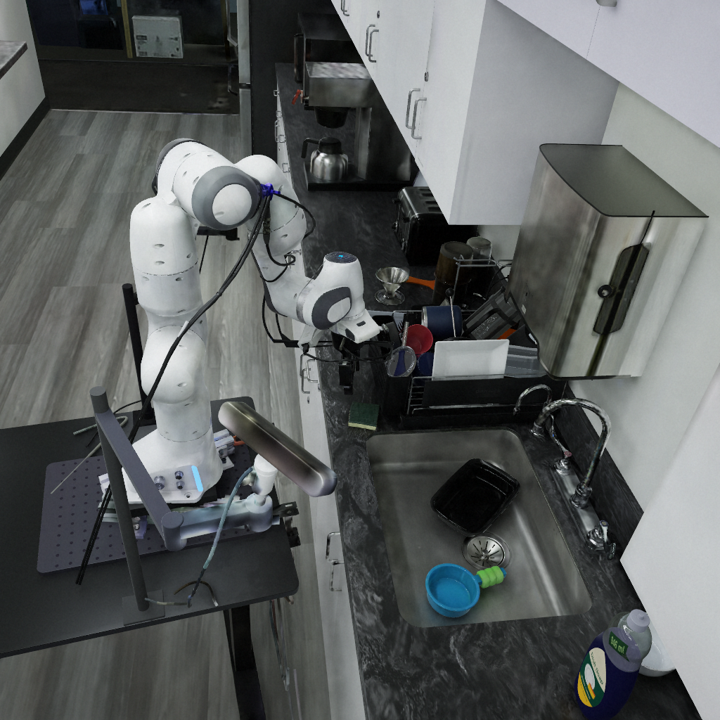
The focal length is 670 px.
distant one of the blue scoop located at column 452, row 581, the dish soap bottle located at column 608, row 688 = the blue scoop
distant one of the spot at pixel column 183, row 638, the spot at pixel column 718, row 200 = the spot at pixel column 183, row 638
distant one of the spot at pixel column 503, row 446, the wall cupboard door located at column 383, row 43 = the wall cupboard door located at column 383, row 43
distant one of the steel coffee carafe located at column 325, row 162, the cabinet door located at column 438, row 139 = the steel coffee carafe
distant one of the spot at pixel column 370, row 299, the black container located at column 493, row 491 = the spot at pixel column 370, row 299
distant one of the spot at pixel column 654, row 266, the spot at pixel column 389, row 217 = the spot at pixel column 389, row 217
